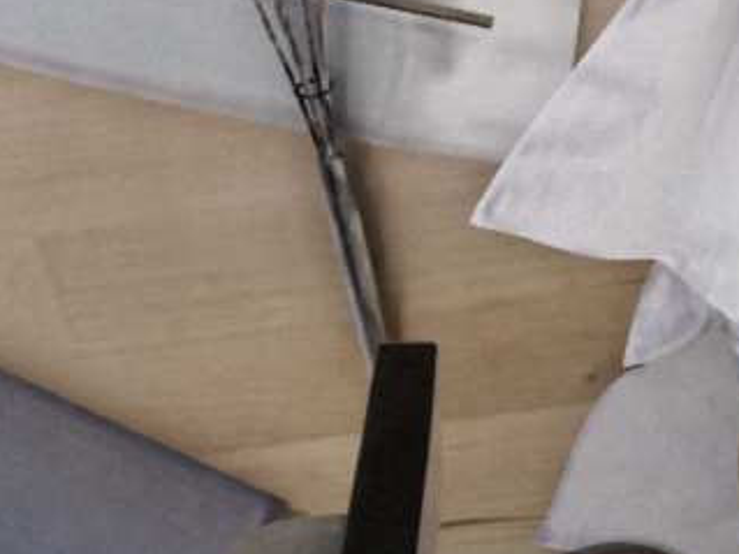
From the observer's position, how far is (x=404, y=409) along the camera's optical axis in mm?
128

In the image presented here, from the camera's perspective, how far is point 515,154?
234 millimetres

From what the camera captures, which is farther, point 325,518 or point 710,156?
point 710,156

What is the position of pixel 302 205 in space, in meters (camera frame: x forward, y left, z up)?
(0.268, 0.015, 0.016)

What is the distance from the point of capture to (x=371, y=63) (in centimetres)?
24.6

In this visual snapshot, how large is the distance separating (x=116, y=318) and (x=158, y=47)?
7.1 cm

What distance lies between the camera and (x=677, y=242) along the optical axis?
249mm

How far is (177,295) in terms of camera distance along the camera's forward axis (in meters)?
0.28

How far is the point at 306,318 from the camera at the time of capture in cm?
28.3

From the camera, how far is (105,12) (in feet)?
0.80

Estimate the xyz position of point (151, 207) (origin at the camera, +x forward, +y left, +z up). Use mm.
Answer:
(270, 48, 16)

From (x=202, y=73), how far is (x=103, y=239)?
0.162ft

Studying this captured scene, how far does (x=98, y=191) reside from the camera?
0.27 m

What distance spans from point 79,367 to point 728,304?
0.507ft

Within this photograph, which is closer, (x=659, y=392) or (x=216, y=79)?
(x=216, y=79)

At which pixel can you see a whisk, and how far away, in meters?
(332,172), 0.250 meters

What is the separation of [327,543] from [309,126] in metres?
0.14

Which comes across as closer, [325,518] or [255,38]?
[325,518]
